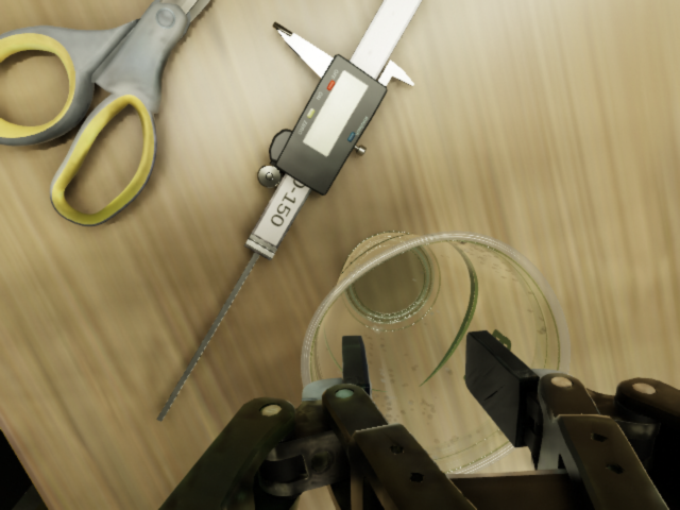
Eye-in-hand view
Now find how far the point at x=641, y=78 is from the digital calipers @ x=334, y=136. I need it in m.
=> 0.164 m.
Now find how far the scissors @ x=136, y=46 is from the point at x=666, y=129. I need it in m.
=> 0.273 m.
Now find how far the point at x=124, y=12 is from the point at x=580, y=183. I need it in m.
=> 0.248 m.
